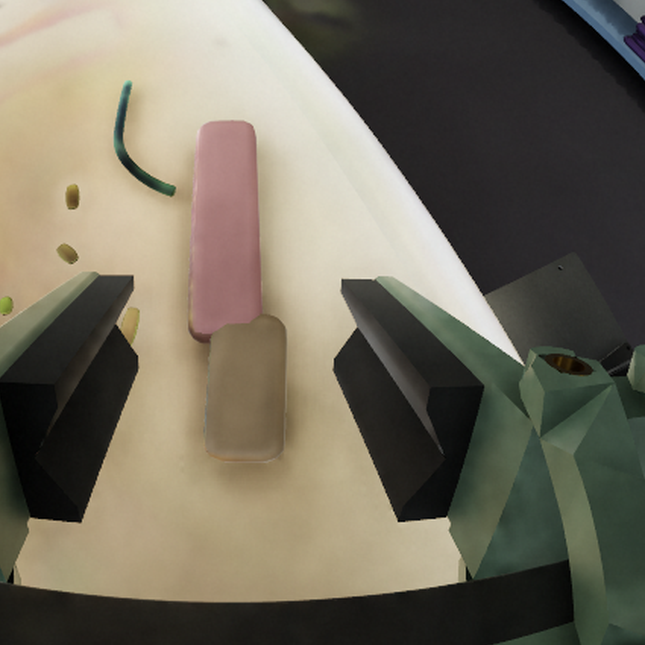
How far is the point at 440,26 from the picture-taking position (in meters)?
1.606

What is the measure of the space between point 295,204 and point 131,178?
50 mm

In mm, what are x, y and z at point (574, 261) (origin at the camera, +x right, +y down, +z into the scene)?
(445, -105, 768)

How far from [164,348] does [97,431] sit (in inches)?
1.93

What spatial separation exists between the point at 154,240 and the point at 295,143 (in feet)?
0.186

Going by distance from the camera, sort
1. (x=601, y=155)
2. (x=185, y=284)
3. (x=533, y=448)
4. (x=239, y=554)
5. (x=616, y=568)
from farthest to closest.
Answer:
(x=601, y=155), (x=185, y=284), (x=239, y=554), (x=533, y=448), (x=616, y=568)

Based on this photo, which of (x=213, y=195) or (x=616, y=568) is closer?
(x=616, y=568)

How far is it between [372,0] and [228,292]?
77.02 inches

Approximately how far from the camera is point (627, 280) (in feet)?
4.176

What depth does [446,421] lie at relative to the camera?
5.8 cm

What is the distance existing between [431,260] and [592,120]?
191.2cm

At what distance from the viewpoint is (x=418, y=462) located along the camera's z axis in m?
0.064

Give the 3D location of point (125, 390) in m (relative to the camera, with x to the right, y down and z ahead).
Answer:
(-0.037, 0.013, 0.085)

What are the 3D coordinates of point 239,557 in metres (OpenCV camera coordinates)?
(-0.018, 0.054, 0.100)

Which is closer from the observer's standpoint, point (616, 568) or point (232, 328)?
point (616, 568)

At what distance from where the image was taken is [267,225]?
0.442ft

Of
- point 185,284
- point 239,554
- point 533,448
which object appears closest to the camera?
point 533,448

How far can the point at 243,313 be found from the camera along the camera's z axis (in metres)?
0.113

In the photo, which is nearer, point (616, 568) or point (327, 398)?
point (616, 568)

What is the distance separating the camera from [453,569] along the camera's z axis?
0.108 metres

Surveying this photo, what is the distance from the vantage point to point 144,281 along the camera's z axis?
0.121 meters

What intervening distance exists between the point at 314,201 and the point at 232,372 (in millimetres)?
61

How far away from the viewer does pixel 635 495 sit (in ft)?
0.092
